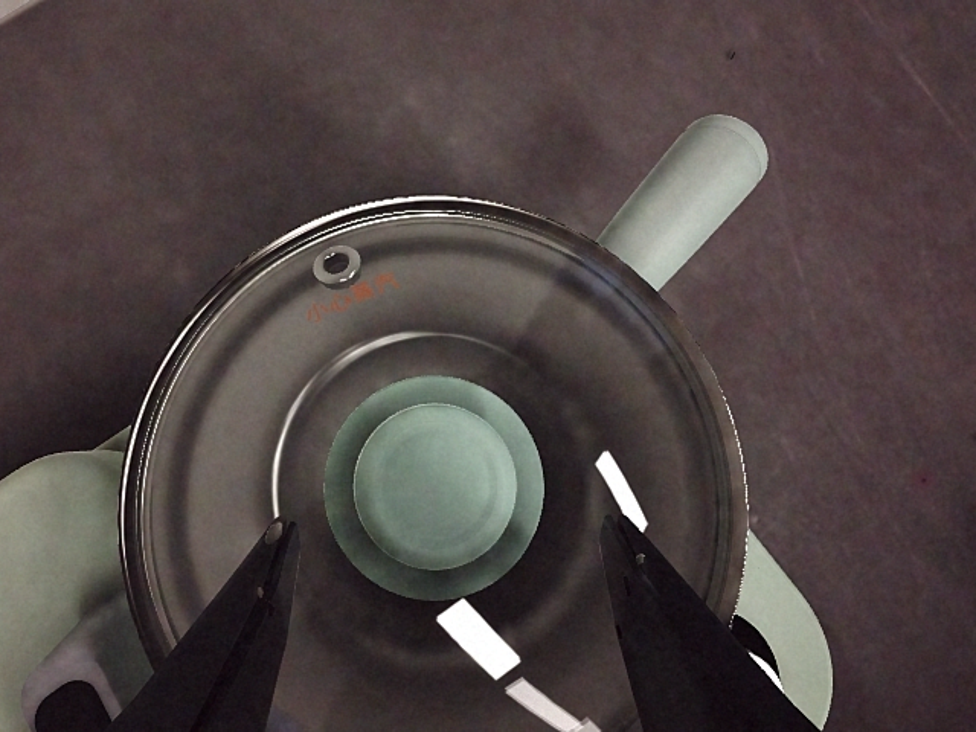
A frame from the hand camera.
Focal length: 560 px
Lateral shift needed to align the end effector with the small green pot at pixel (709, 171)? I need it in meters. -> 0.088 meters right, approximately.
am i left of the spot at pixel (900, 668) -> Yes
is the spot at pixel (244, 272) left of the jaws -> Yes
Can you confirm the jaws are lined up with the spot at pixel (758, 177) to within 0.047 meters? -> No
How far to go forward till I'm level with the small green pot? I need it in meters. -> About 0.120 meters.
How far should the end effector advance along its axis to be level with the spot at pixel (244, 272)? I need it in meters. -> Something like 0.072 meters.
Work out how far the spot at pixel (900, 668) is from the camera's viewpoint. I need it in meters. -> That's 0.269 meters.
